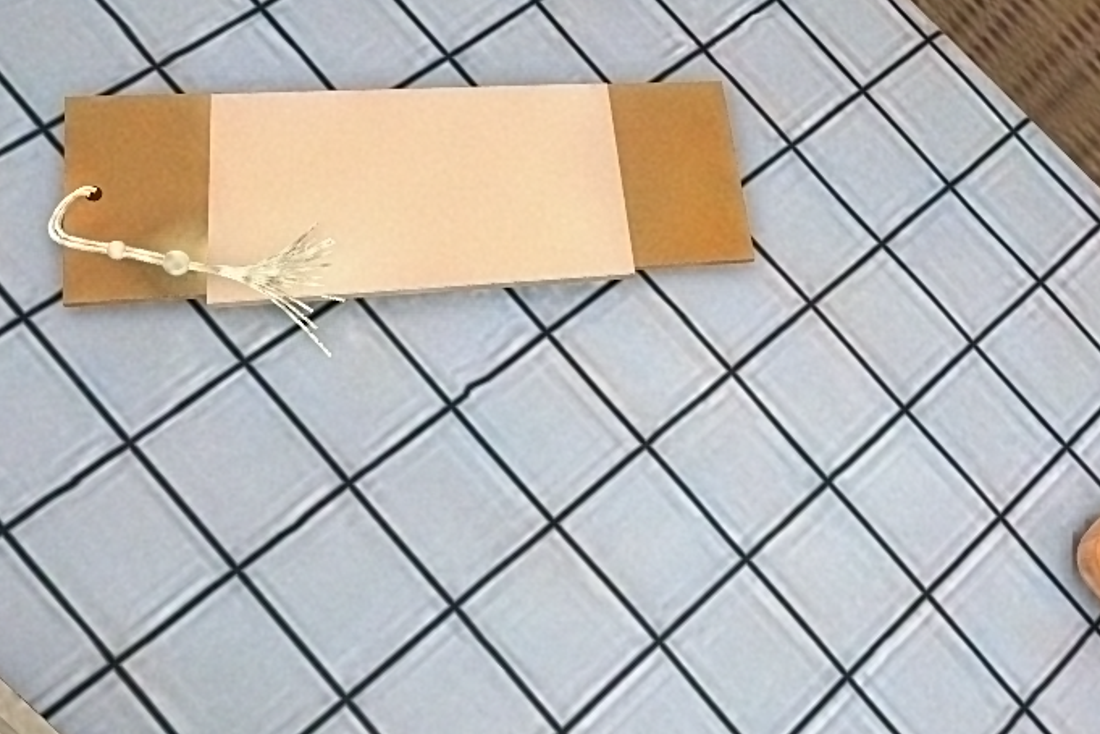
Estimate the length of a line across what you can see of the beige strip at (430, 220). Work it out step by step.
Real size ≈ 21.2 cm
Opposite edges: (48, 230), (745, 213)
Size in the image = √((745 − 48)² + (230 − 213)²) = 697 px
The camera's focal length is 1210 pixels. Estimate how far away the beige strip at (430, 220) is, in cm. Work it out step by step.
Distance from the camera = focal length × real size ÷ size in the image = 1210 × 21.2 ÷ 697 = 36.8 cm
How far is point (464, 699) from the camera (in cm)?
34.5
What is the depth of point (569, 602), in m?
0.361
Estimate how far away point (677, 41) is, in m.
0.433
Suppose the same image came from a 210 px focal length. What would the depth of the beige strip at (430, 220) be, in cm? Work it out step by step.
Distance from the camera = focal length × real size ÷ size in the image = 210 × 21.2 ÷ 697 = 6.4 cm
